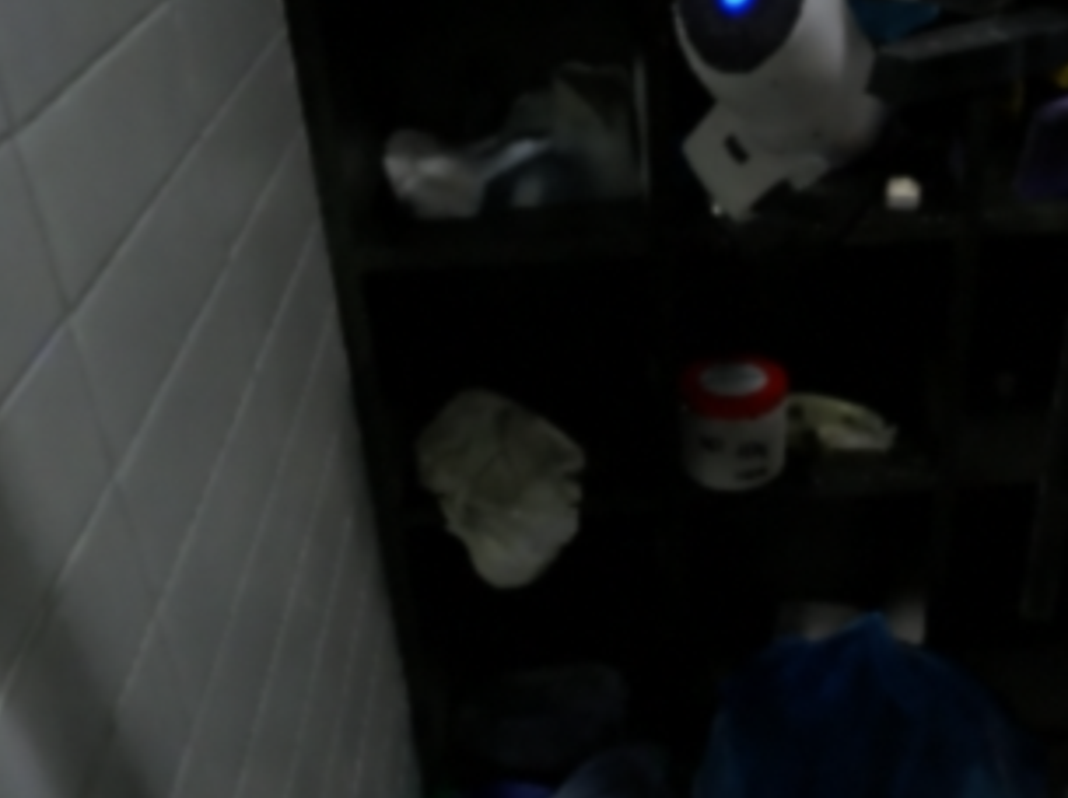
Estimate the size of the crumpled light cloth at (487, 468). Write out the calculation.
Real size: about 16.3 cm
Edges: (436, 416), (563, 544)
Apparent size = sqrt((563 - 436)^2 + (544 - 416)^2) = 180 px
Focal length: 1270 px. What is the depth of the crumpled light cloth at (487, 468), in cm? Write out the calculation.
Distance from the camera = focal length * real size / apparent size = 1270 * 16.3 / 180 = 115.0 cm
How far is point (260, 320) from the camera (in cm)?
79.5
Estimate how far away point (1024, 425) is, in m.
1.23
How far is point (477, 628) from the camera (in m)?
1.46
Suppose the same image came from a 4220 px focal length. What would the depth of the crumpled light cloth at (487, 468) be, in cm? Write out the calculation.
Distance from the camera = focal length * real size / apparent size = 4220 * 16.3 / 180 = 382.1 cm
